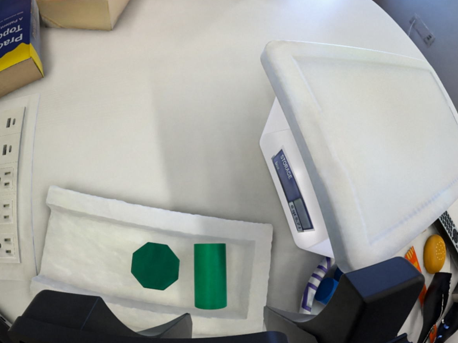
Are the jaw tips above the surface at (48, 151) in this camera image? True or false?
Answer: false
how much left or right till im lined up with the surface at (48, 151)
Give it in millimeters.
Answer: left: 194 millimeters
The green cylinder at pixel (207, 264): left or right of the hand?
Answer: left
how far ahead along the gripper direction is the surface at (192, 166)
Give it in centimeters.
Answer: 15.0 centimeters
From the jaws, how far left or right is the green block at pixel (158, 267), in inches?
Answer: left: 2.0 inches
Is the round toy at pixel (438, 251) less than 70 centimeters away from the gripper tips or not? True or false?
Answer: true
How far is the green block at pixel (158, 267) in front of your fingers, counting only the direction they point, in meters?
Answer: 0.043 meters
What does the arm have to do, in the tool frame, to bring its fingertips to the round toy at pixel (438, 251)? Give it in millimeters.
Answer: right: 378 millimeters / down: 90 millimeters / forward: 109 millimeters
